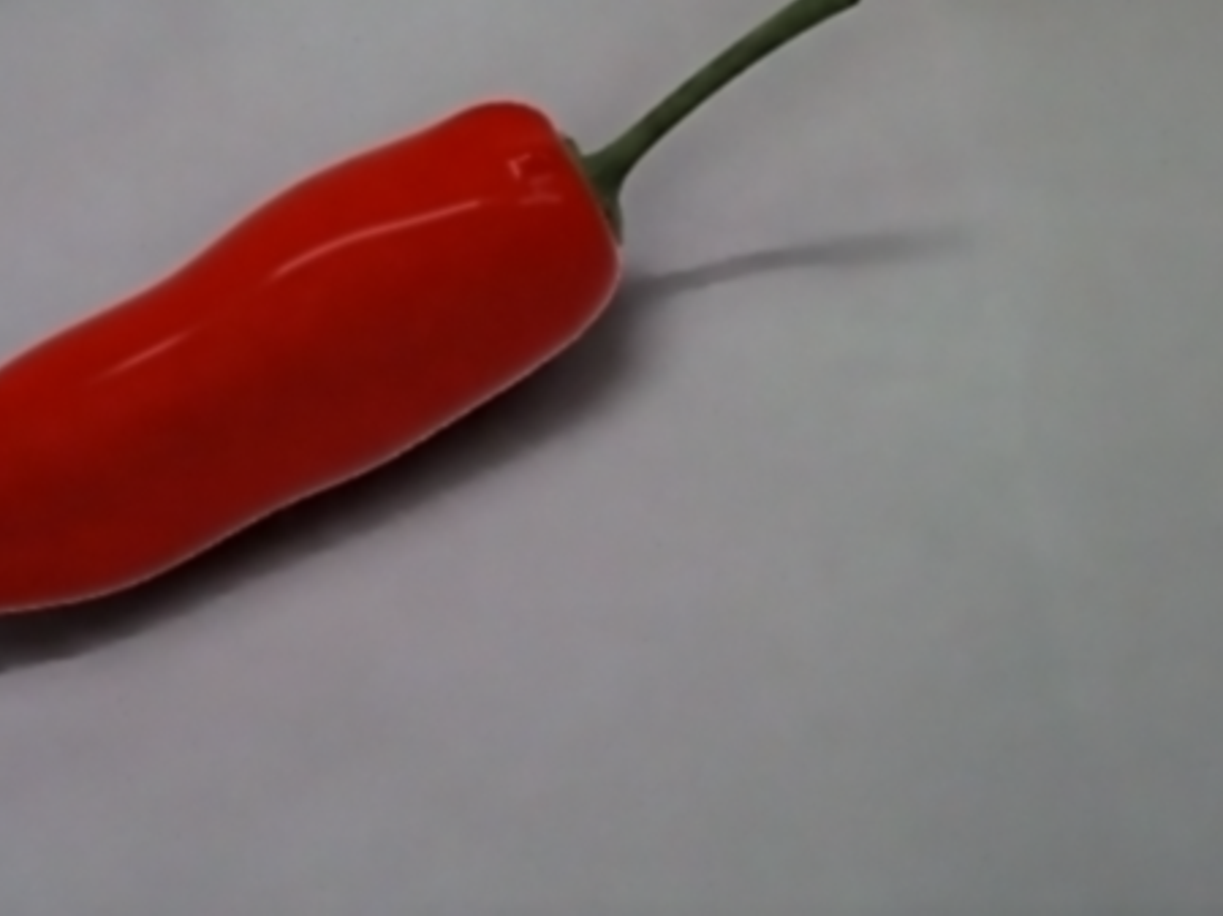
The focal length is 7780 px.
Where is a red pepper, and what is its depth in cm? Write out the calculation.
Location: (308, 292)
Edge pixels: (254, 209), (403, 450)
Size in pixels = √((403 − 254)² + (450 − 209)²) = 283 px
True size ≈ 4.0 cm
Depth = focal length × true size / size in pixels = 7780 × 4.0 / 283 = 110.0 cm
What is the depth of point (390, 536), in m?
1.079
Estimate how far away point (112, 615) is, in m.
1.083
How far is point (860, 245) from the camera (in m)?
1.093
